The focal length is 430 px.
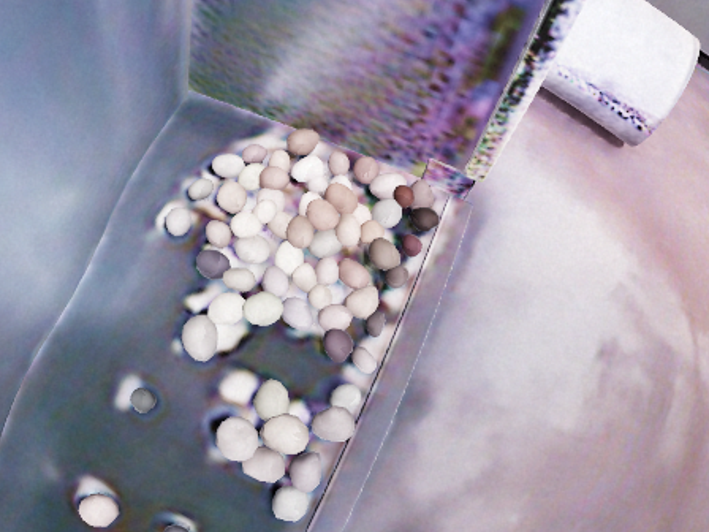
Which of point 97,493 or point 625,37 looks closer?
point 97,493

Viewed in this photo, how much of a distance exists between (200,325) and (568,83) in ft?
0.535

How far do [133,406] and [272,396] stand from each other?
42 millimetres

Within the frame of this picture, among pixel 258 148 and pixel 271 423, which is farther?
pixel 258 148

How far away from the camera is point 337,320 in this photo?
119 millimetres

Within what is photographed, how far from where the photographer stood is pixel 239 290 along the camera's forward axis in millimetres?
123

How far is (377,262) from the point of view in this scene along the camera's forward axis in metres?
0.126

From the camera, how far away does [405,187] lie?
0.435 feet

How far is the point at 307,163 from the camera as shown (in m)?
0.134

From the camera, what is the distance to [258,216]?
0.123 m

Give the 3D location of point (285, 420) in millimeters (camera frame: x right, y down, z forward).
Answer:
(-18, 41, 108)

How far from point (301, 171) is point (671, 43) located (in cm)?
15.2

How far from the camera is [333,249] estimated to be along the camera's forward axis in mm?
127

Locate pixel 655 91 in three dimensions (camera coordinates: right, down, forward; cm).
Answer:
(11.7, -6.5, 12.8)

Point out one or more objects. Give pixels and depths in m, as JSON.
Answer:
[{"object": "pale grey pebble", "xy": [195, 339], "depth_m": 0.111}]

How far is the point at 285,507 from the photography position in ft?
0.330

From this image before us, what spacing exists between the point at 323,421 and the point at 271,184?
7.1cm
